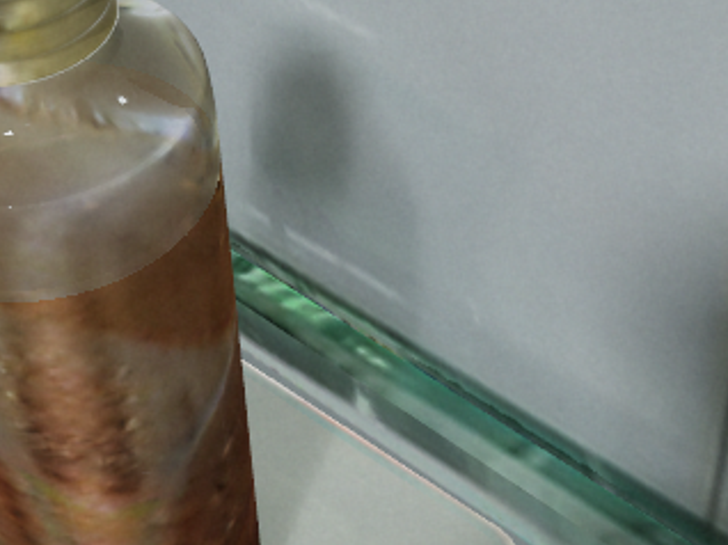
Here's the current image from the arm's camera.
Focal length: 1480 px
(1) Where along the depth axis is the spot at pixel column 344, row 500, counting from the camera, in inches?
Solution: 11 inches
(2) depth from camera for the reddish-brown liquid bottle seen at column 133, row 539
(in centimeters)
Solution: 22 centimeters
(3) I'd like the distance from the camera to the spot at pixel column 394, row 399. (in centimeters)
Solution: 32 centimeters
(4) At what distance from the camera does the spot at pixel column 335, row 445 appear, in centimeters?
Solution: 29 centimeters
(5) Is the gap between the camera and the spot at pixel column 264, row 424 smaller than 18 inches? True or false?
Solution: true
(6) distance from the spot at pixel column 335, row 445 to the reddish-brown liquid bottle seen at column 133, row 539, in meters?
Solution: 0.07 meters
